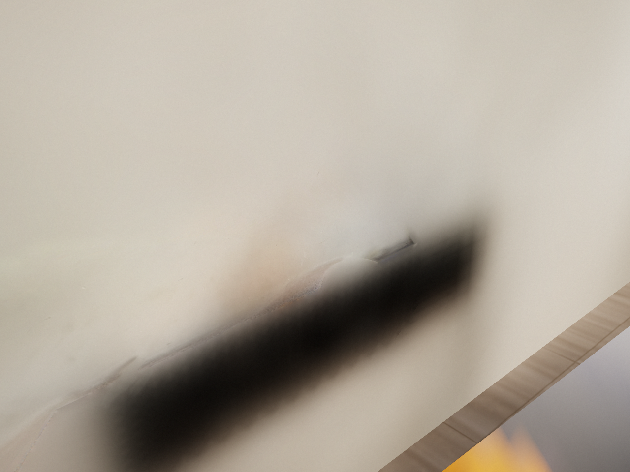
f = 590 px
From the lens, the point at (277, 228) is about 115.0 cm away.
The z-distance from the camera to the point at (171, 354) is 107.3 cm.
Comparing how far the point at (229, 284) and the point at (524, 61) are from the camera, the farther is the point at (524, 61).
A string stretched from the point at (277, 228) to the point at (229, 284) would measure 14.4 cm.
The z-distance from the camera to the point at (277, 151) is 109.2 cm.
The point at (385, 49) has a depth from the camera of 119.5 cm.
Between the point at (524, 61) and the point at (385, 49), the distance is 53.4 cm.
The z-distance from the camera to the point at (525, 4) is 146.3 cm.
